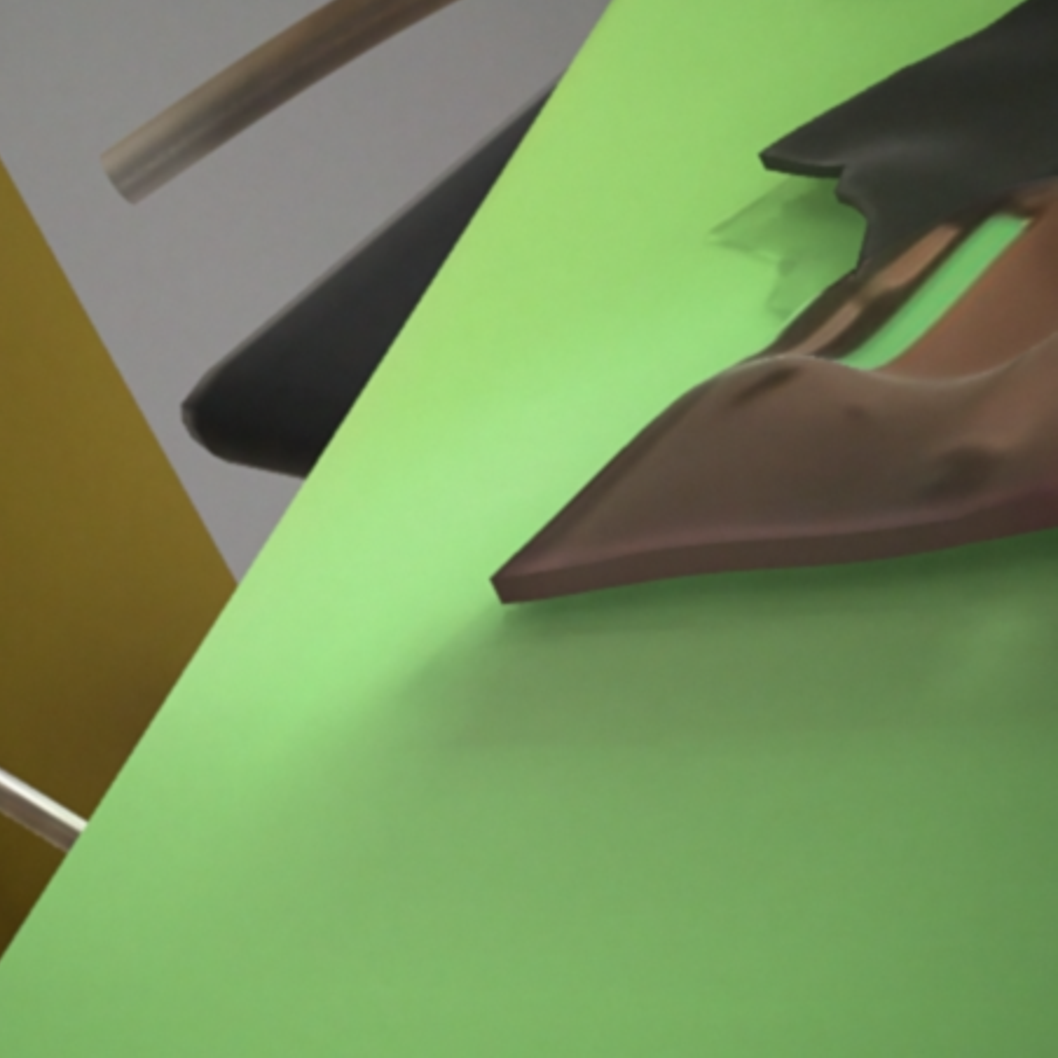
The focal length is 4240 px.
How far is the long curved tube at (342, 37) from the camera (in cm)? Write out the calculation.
Actual span ≈ 1.8 cm
Endpoints: (323, 5), (355, 60)
Apparent span = √((355 − 323)² + (60 − 5)²) = 64 px
Distance from the camera = focal length × actual span / apparent span = 4240 × 1.8 / 64 = 119.2 cm
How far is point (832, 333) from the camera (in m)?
0.745
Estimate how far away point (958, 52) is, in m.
0.817
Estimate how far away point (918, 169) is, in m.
0.769
